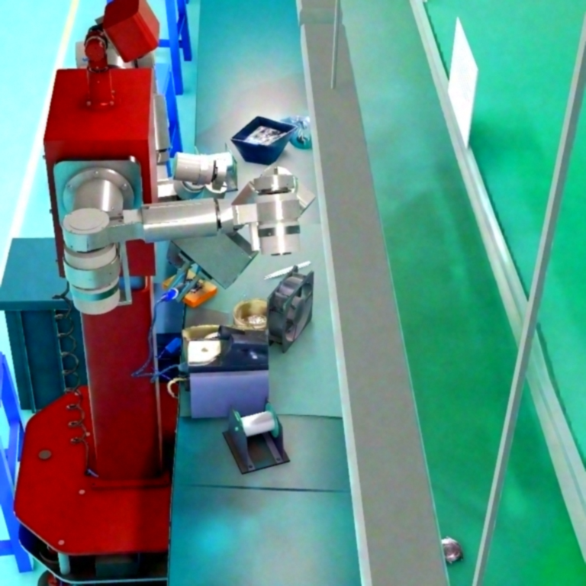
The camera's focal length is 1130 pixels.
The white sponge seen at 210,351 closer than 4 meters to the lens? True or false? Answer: True.
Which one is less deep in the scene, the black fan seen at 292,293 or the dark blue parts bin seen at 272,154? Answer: black fan
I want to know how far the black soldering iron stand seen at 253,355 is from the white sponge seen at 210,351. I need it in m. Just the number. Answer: 0.09
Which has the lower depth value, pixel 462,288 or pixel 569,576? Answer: pixel 569,576
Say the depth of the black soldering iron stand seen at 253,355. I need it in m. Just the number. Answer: 2.05
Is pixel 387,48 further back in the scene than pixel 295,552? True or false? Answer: True.
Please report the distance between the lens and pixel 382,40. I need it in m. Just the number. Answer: 3.40
